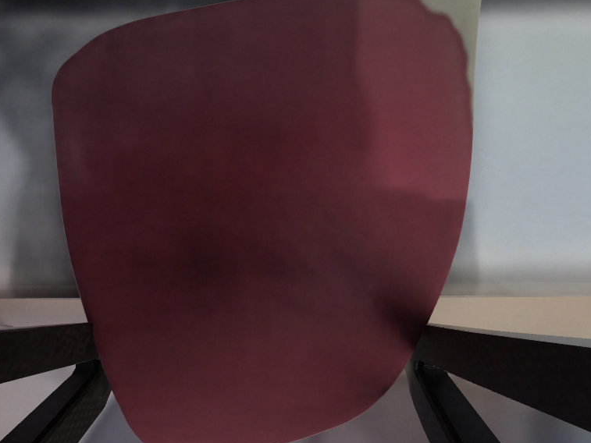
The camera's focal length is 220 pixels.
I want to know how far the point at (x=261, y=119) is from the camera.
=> 6.3 centimetres
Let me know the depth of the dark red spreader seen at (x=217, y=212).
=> 6.0 centimetres
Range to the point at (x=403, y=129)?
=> 6.1 centimetres
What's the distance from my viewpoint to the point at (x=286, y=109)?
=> 6.3 centimetres
